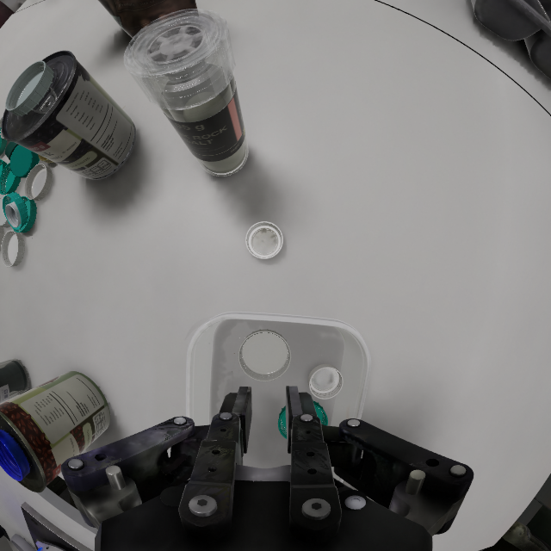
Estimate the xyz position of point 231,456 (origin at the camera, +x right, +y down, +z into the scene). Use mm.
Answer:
(-13, 55, 69)

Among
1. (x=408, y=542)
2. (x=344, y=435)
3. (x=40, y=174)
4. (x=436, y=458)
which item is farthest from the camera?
(x=40, y=174)

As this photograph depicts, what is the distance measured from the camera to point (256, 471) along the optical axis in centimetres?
6.9

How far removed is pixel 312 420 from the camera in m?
0.099

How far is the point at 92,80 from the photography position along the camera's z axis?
12.8 cm

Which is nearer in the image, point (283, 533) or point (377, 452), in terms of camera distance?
point (283, 533)

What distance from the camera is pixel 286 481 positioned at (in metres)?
0.065

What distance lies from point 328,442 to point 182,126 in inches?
6.54

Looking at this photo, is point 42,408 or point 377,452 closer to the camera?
point 377,452

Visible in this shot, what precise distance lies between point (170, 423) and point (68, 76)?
212 mm

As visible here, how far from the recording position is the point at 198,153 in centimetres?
16.3

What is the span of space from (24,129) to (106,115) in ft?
0.217

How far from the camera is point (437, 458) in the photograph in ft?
0.207

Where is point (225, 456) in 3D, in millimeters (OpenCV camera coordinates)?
(-15, 55, 69)

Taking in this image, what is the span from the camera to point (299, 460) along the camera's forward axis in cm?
6.8

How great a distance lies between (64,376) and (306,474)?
0.821 ft

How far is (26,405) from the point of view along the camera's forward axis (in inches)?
4.99
